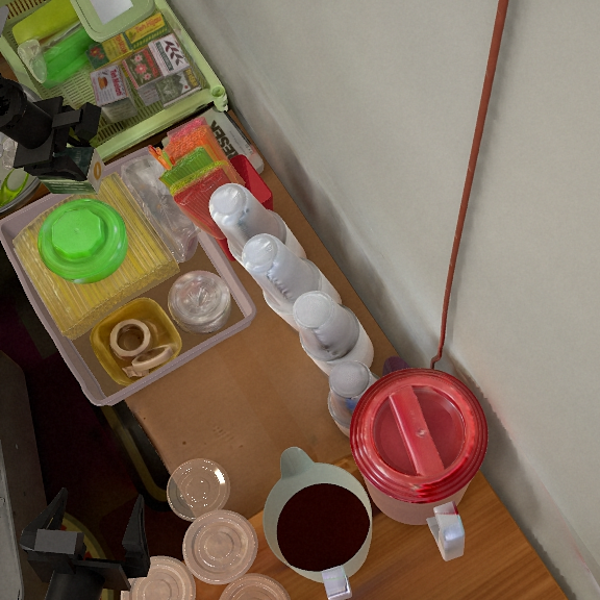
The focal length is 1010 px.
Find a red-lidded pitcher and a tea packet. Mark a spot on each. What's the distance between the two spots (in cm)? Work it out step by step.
Red-lidded pitcher: at (445, 526), depth ≈ 121.2 cm
Tea packet: at (141, 42), depth ≈ 171.4 cm
Offset in the image plane ≈ 86.3 cm
Depth offset = 171.4 - 121.2 = 50.2 cm
Distance = sqrt(offset in the image plane^2 + depth offset^2) = sqrt(86.3^2 + 50.2^2) = 99.8 cm
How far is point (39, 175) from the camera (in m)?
1.444
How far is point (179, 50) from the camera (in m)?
1.701
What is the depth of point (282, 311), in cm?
149.6
